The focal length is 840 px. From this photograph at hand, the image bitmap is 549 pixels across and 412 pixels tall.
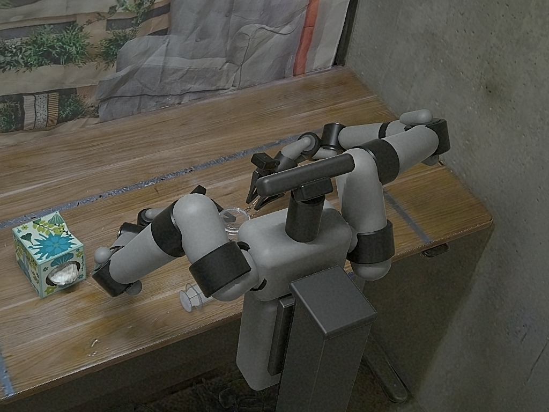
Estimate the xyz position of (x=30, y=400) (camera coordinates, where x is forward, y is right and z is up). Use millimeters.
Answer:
(2650, -769, -612)

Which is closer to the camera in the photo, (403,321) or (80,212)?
(80,212)

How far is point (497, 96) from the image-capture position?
6.823ft

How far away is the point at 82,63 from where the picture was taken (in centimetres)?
211.2

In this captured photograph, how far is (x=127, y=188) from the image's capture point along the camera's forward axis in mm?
2134

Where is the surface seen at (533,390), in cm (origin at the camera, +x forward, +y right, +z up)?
(224.6, 69.0, -49.3)

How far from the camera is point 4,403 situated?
5.516 ft

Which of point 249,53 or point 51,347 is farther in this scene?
point 249,53

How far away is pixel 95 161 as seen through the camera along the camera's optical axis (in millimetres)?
2193

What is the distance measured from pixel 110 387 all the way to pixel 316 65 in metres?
1.22

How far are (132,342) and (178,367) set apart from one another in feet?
3.38

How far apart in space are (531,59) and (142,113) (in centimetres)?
104.8

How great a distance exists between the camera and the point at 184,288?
191.7 centimetres

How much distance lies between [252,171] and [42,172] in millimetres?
538

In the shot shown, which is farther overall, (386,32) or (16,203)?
(386,32)

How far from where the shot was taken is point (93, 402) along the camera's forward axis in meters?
2.67

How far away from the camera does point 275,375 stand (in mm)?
1712
